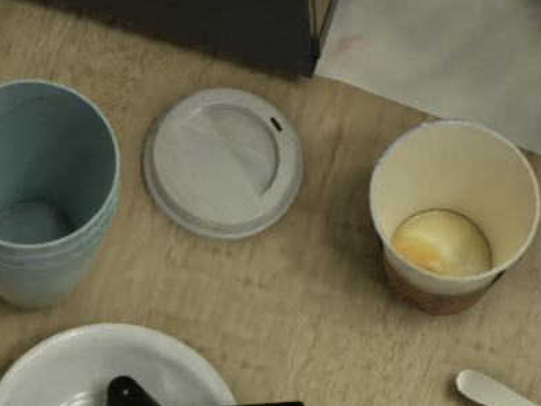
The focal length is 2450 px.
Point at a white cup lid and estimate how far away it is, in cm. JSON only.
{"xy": [238, 186], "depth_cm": 136.6}
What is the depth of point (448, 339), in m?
1.363
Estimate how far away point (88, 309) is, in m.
1.356
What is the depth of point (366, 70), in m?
1.404
